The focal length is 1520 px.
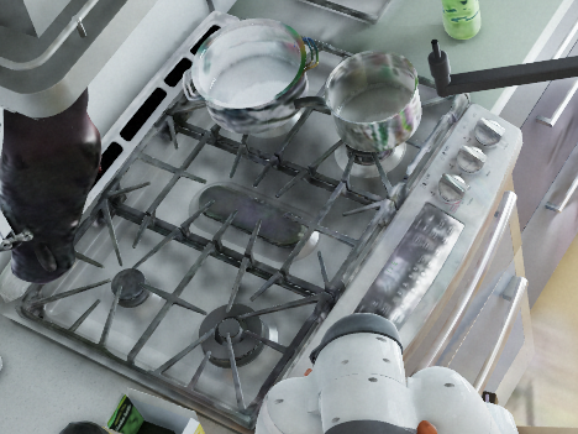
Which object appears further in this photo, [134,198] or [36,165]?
[134,198]

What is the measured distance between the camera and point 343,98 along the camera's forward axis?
2.88m

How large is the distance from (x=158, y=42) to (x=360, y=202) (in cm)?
55.0

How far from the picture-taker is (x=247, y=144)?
2.89 metres

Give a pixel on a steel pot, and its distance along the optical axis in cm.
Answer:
[385,111], 284.9 cm

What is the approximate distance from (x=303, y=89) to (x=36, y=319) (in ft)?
2.16

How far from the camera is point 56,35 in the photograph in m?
2.04

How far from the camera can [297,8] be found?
311.5cm

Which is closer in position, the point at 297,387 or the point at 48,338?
the point at 297,387

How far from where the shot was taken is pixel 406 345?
2620mm

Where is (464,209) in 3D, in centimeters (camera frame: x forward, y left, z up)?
(274.3, -31.8, 1.3)

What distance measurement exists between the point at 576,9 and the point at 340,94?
1.933ft

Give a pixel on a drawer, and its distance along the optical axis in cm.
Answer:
(562, 208), 336.5 cm

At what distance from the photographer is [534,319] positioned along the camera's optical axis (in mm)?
3626

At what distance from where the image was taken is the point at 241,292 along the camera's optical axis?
9.078ft

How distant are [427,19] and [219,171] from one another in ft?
1.70

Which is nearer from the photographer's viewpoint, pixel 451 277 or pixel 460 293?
pixel 451 277

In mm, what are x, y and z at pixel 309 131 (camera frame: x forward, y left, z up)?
(2958, -40, 166)

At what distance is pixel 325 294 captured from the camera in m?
2.64
